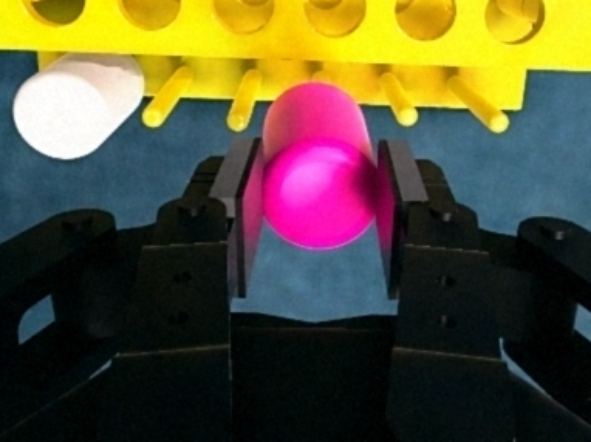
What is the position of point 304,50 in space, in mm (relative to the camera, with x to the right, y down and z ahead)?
(3, -60, 227)

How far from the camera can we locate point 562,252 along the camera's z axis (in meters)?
0.10

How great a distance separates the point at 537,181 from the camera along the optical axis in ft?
1.12

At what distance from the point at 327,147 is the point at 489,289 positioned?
73 mm

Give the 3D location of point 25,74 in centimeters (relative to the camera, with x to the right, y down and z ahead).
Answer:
(-13.0, -7.1, 32.1)

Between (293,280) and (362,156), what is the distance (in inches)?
8.57

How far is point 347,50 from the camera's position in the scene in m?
0.23

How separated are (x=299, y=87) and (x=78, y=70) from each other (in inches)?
3.67

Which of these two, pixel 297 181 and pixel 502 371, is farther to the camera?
pixel 297 181

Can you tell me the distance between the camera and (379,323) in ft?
0.30

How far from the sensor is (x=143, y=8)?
0.29m

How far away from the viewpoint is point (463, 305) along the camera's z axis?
0.272ft

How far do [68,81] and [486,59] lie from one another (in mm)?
148

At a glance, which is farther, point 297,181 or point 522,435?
point 297,181

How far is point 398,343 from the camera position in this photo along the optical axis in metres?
0.08

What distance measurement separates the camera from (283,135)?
164 mm
